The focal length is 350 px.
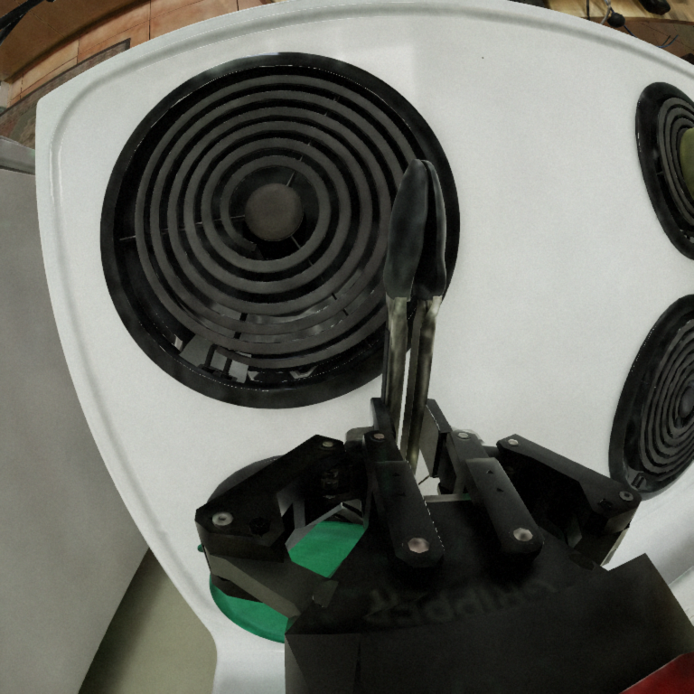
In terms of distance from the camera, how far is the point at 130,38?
31.51 inches

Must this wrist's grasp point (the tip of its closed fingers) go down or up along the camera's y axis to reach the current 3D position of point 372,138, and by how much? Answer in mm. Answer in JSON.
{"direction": "up", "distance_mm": 161}

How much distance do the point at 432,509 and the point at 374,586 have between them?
0.104 ft

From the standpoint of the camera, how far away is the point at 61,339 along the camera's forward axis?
0.207 m

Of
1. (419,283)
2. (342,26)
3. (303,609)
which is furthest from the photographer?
(342,26)

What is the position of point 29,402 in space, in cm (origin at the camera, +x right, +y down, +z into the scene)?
(-42.6, 7.4, 33.5)

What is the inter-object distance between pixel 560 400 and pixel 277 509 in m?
0.260

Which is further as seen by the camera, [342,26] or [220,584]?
[342,26]

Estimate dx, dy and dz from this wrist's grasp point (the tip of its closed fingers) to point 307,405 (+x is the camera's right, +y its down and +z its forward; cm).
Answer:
(-5.2, 0.6, 6.6)

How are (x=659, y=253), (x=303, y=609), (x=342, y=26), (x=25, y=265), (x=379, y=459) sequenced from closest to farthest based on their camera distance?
(x=303, y=609) → (x=379, y=459) → (x=342, y=26) → (x=659, y=253) → (x=25, y=265)

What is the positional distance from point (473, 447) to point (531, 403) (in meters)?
0.173

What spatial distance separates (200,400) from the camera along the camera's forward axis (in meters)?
0.231

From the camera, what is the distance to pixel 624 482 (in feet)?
0.898

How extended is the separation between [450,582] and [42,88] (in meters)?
1.873

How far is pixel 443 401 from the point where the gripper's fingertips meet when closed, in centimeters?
8.9

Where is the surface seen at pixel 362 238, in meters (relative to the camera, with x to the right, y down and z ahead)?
(0.009, -0.065, 0.205)

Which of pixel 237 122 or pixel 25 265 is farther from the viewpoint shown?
pixel 25 265

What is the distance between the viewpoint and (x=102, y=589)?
35.2 cm

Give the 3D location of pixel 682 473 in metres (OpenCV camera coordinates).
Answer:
(0.428, 0.161, 0.285)

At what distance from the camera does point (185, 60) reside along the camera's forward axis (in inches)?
6.83

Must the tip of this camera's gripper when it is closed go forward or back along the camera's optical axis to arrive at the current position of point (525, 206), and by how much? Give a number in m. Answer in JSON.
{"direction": "forward", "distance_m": 0.049}

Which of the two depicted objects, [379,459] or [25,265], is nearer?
[379,459]

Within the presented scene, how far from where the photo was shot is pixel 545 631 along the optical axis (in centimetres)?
3.0

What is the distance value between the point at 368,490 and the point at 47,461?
49.4cm

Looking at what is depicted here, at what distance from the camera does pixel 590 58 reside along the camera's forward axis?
18.3 centimetres

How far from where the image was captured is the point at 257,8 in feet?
0.530

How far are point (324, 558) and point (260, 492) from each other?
0.701ft
